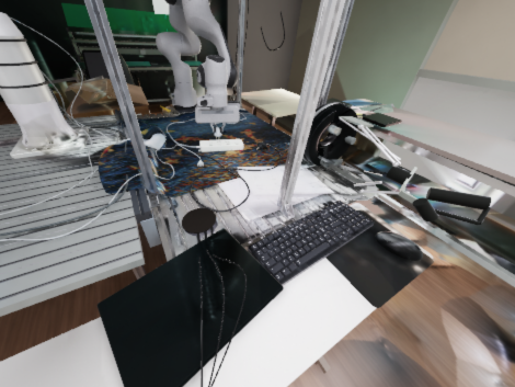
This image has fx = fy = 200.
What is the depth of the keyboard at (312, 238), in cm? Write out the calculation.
True size ≈ 13.2 cm
Edge pixels: (299, 219), (325, 257)
Size in pixels = √((325 - 299)² + (257 - 219)²) = 46 px
Distance from the camera = focal length × true size / size in pixels = 200 × 13.2 / 46 = 57.4 cm
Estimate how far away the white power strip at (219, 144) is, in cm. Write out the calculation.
True size ≈ 22.4 cm
Edge pixels: (196, 146), (243, 144)
Size in pixels = √((243 - 196)² + (146 - 144)²) = 47 px
Distance from the camera = focal length × true size / size in pixels = 200 × 22.4 / 47 = 95.3 cm
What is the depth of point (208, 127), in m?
1.21
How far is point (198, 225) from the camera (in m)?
0.59
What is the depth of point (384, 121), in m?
1.41
